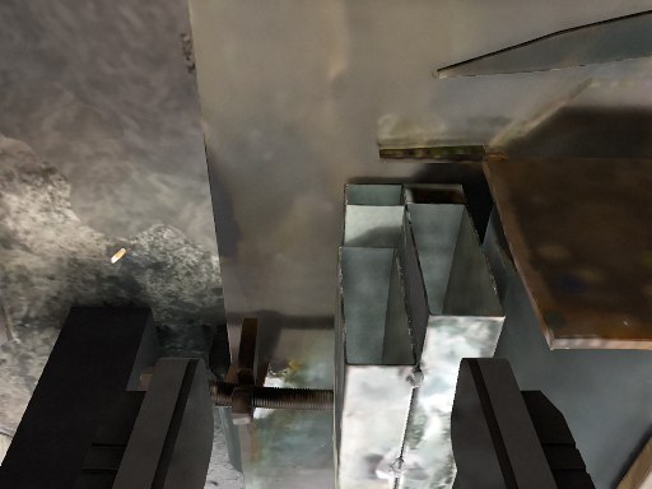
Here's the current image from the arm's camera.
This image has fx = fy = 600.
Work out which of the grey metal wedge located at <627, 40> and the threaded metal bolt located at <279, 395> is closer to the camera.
That's the grey metal wedge.
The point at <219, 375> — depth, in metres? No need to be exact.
Approximately 0.99 m.
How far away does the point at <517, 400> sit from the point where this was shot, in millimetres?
Somewhere near 89 mm.
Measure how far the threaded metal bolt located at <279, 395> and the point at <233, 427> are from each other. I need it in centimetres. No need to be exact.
Roughly 70 cm in a straight line.
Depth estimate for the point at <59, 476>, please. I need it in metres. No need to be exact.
I'd estimate 0.81 m.
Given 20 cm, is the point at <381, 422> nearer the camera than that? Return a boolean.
False
